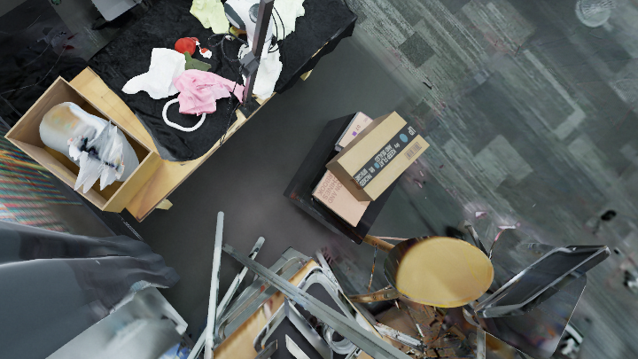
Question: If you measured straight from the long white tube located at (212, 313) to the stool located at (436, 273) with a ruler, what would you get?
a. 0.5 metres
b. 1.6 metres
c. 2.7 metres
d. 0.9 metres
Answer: d

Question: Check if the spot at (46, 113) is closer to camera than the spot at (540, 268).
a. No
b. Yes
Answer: b

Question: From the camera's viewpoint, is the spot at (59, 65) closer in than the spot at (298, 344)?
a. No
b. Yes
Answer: a

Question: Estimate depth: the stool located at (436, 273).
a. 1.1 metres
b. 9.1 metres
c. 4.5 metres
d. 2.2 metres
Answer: d

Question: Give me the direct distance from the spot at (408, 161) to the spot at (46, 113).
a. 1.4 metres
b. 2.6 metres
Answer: a

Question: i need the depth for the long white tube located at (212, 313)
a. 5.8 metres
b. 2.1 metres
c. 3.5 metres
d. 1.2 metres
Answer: b

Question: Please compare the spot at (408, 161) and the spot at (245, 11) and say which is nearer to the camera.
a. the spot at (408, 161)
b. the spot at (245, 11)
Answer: b

